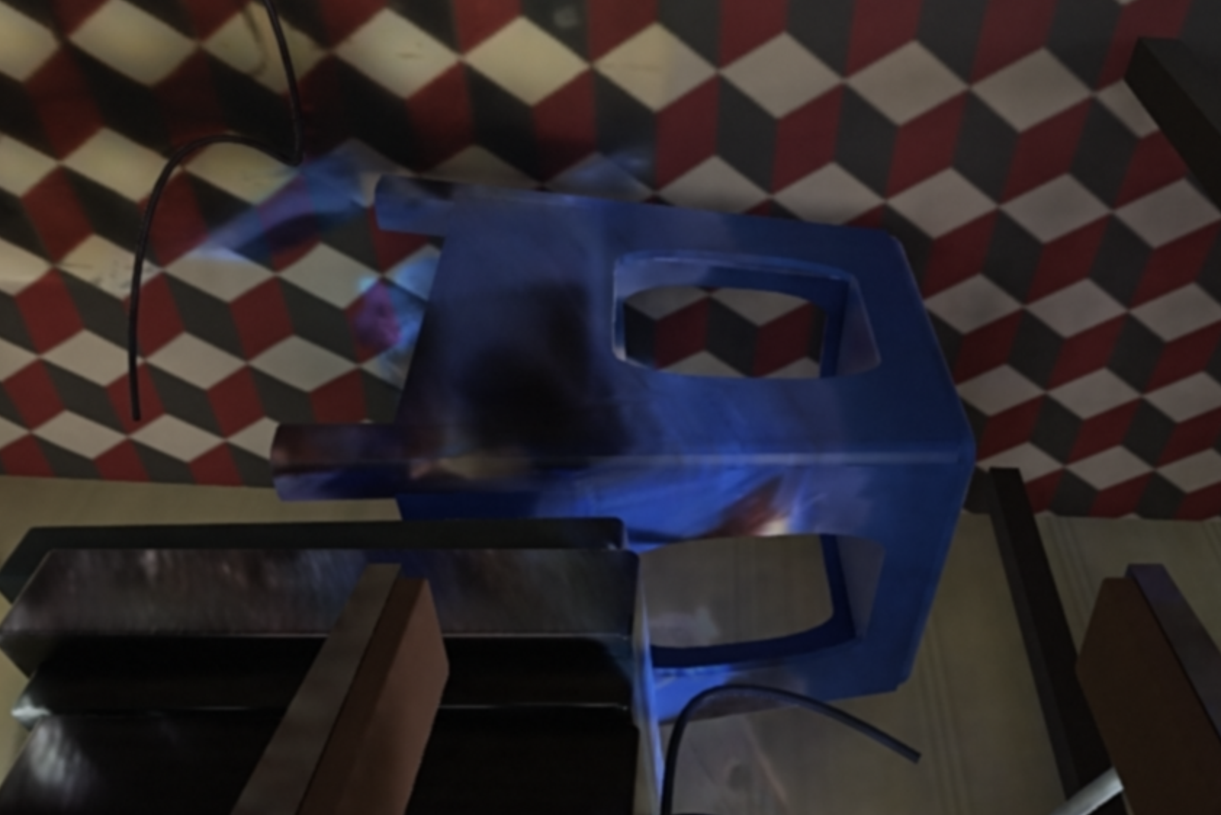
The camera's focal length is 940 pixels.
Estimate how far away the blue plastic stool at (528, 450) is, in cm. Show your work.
Real size ≈ 45.2 cm
Edge pixels: (280, 423), (964, 500)
Size in pixels = √((964 − 280)² + (500 − 423)²) = 688 px
Depth = focal length × real size ÷ size in pixels = 940 × 45.2 ÷ 688 = 61.8 cm
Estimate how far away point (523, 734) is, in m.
0.467
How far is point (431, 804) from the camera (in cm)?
44.0
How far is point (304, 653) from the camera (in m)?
0.486
